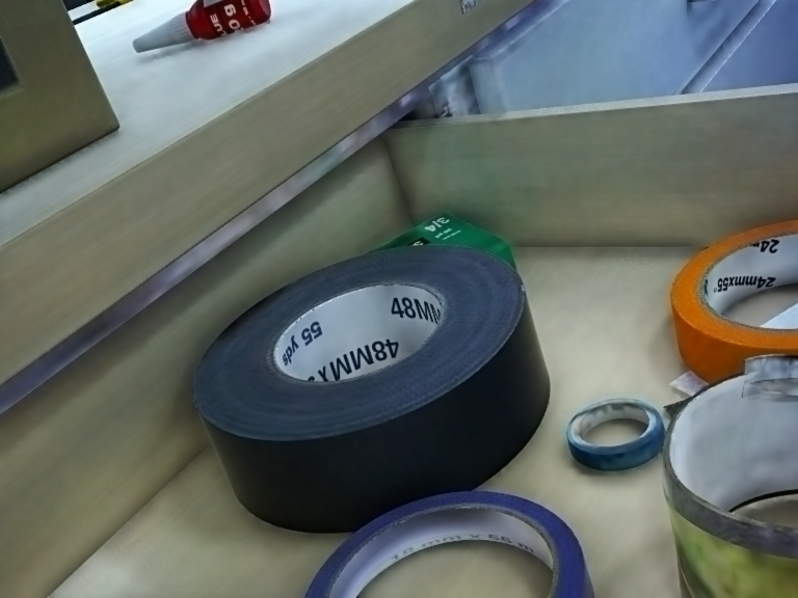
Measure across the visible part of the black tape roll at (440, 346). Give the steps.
Physical span ≈ 13.9 cm
Edge pixels: (213, 444), (536, 329)
Apparent span = √((536 − 213)² + (444 − 329)²) = 343 px
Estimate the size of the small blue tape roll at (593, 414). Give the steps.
Physical span ≈ 3.7 cm
Edge pixels: (568, 444), (663, 425)
Apparent span = √((663 − 568)² + (444 − 425)²) = 97 px
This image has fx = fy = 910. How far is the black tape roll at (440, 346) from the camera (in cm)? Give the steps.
Distance from the camera = focal length × physical span / apparent span = 910 × 13.9 / 343 = 36.9 cm
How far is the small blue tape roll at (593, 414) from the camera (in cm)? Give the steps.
Distance from the camera = focal length × physical span / apparent span = 910 × 3.7 / 97 = 34.7 cm
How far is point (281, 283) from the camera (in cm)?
48.4
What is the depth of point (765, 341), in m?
0.343
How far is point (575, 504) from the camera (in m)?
0.336
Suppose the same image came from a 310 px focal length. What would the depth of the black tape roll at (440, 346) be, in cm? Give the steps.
Distance from the camera = focal length × physical span / apparent span = 310 × 13.9 / 343 = 12.6 cm
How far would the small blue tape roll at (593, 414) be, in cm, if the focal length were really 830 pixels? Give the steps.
Distance from the camera = focal length × physical span / apparent span = 830 × 3.7 / 97 = 31.7 cm
